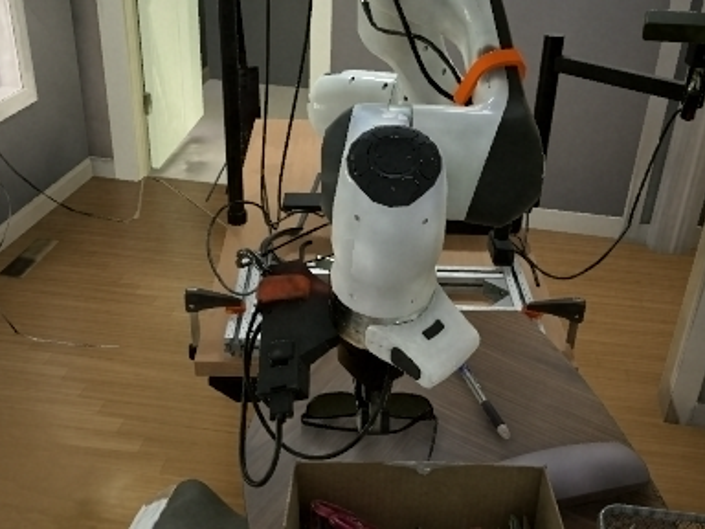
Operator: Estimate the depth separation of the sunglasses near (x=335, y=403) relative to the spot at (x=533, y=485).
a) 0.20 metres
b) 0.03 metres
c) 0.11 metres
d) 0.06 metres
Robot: a) 0.20 metres
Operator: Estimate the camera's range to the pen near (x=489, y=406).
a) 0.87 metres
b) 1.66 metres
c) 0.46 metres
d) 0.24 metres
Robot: a) 0.87 metres
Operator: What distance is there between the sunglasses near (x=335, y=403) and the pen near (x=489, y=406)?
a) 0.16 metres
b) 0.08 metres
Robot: a) 0.16 metres
